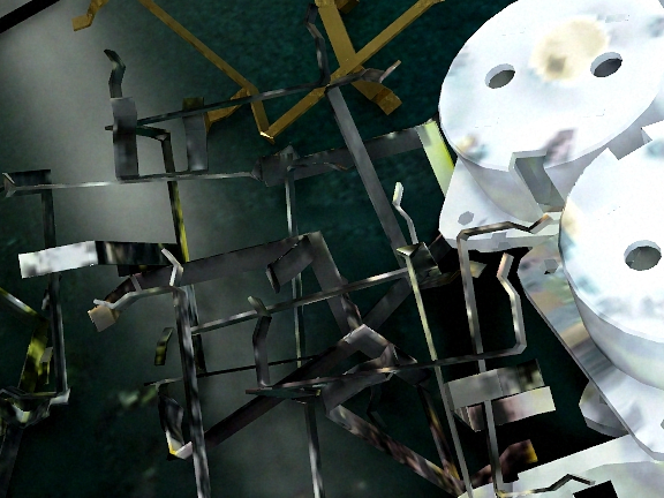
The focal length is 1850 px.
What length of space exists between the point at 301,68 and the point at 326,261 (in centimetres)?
10.5

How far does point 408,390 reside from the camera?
1.065 ft

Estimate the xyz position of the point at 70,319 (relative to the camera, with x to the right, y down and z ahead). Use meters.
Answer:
(-0.052, 0.014, 0.369)

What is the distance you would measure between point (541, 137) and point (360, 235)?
2.65 inches

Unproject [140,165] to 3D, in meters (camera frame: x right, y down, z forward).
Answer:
(-0.041, -0.018, 0.396)

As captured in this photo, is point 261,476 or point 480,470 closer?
point 480,470

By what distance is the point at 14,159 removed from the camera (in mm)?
414

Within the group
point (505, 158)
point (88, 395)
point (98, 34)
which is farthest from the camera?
point (98, 34)

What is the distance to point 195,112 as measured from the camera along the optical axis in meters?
0.325

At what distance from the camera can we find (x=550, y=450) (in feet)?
0.999

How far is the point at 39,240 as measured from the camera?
39.1 centimetres

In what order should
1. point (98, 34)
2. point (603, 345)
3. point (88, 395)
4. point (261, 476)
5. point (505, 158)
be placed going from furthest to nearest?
point (98, 34) → point (88, 395) → point (261, 476) → point (505, 158) → point (603, 345)

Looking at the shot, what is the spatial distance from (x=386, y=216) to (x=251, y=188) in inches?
2.42

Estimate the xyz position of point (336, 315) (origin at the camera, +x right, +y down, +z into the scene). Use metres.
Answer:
(0.001, 0.011, 0.308)

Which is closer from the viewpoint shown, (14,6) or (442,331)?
(442,331)

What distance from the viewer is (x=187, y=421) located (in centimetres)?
33.8

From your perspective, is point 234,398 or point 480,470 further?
point 234,398

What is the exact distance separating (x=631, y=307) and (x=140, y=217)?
14.6cm

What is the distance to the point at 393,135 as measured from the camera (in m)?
0.343

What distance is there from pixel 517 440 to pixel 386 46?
116 mm

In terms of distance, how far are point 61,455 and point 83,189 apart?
74mm

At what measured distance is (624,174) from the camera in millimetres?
279

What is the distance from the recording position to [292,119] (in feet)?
1.226
